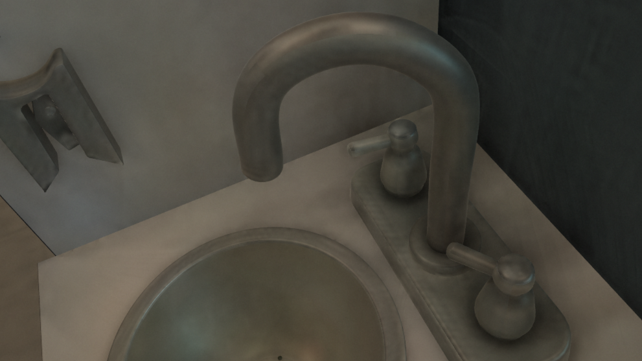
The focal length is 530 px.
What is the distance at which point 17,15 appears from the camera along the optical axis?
24.0 cm

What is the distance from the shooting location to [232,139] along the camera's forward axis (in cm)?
33.9

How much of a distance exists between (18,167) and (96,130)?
5.5 centimetres

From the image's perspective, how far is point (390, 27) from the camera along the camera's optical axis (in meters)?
0.182

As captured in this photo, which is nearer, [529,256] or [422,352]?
[422,352]

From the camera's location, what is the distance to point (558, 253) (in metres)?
0.300

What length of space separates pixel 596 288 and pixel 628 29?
0.141m

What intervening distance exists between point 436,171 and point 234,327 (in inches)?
7.21

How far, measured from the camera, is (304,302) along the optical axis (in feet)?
1.128

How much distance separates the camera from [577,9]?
0.748 feet

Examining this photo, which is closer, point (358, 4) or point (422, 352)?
point (422, 352)

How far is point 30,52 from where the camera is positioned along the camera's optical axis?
0.832 ft

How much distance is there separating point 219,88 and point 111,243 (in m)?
0.129

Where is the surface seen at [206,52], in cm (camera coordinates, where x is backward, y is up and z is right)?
(-29.1, 7.0, -6.2)

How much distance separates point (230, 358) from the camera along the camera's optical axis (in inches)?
13.49

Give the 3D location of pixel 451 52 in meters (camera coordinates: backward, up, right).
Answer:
(-0.193, 0.046, 0.047)

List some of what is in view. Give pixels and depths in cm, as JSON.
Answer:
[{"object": "spout", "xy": [456, 148], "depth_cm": 22.3}, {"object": "tap handle", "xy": [398, 139], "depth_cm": 29.0}]
